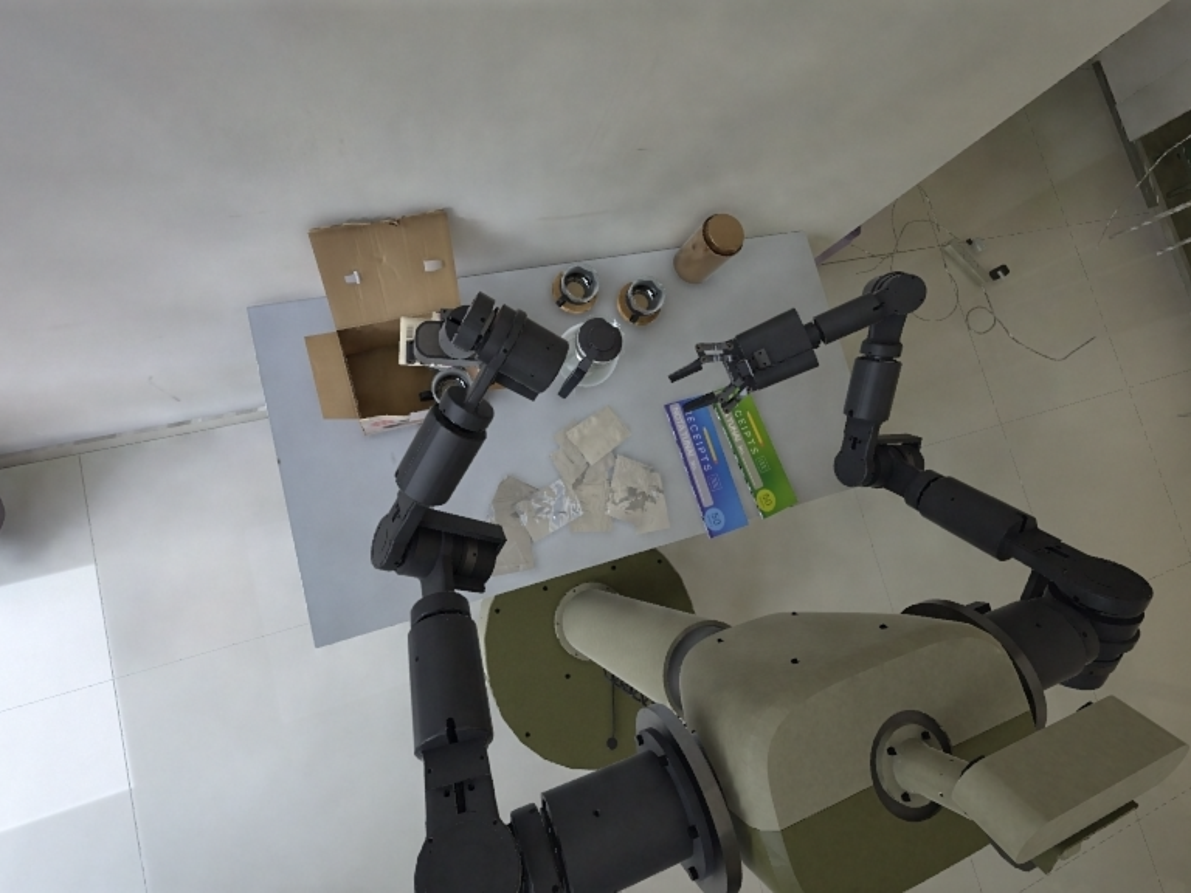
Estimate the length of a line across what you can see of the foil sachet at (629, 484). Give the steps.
Actual size ≈ 12.1 cm
Endpoints: (621, 520), (635, 460)
Size in the image = √((635 − 621)² + (520 − 460)²) = 62 px
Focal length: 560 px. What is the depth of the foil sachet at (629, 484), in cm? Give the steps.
Distance = focal length × actual size ÷ size in the image = 560 × 12.1 ÷ 62 = 109.3 cm
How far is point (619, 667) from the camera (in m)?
1.00
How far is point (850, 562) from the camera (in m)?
2.03
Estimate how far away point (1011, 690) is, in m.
0.53
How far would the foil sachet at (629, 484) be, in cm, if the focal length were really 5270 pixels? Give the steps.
Distance = focal length × actual size ÷ size in the image = 5270 × 12.1 ÷ 62 = 1028.5 cm
